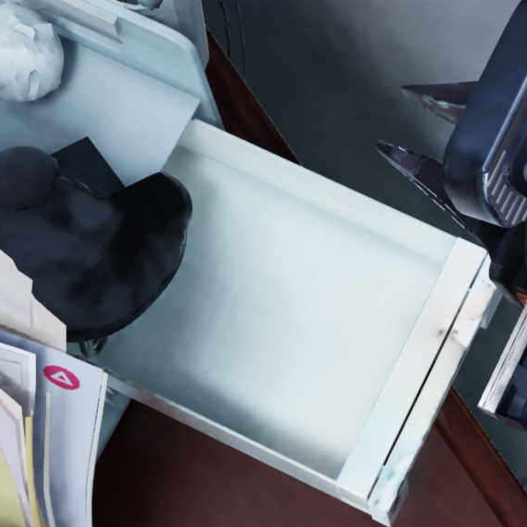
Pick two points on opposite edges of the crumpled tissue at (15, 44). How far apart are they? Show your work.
Real size ≈ 3.9 cm
Opposite edges: (15, 1), (15, 101)
Size in the image = 101 - 1 = 100 px
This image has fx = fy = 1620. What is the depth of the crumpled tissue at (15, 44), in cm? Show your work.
Distance = focal length * real size / size in the image = 1620 * 3.9 / 100 = 63.2 cm
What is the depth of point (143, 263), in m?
0.63
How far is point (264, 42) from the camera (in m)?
1.65
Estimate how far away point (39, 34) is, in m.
0.63
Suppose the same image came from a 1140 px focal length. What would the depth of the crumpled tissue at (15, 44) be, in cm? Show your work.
Distance = focal length * real size / size in the image = 1140 * 3.9 / 100 = 44.5 cm
